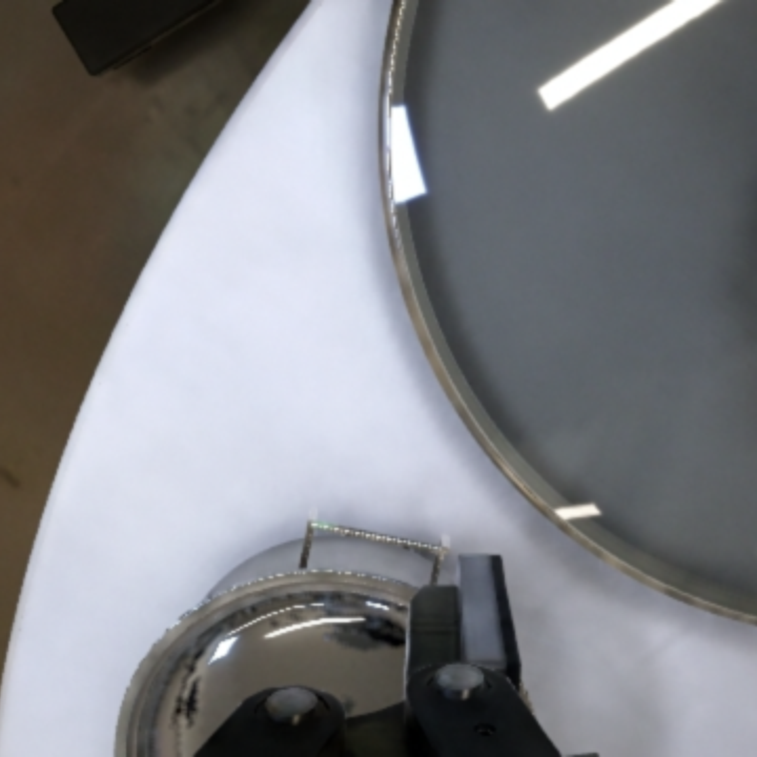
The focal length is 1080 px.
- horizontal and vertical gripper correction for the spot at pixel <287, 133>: Left: 6.6 cm and up: 7.0 cm
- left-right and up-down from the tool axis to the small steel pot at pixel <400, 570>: Left: 3.8 cm and down: 3.3 cm
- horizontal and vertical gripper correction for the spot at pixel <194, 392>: Left: 9.0 cm and up: 0.7 cm
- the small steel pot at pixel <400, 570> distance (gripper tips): 10.2 cm
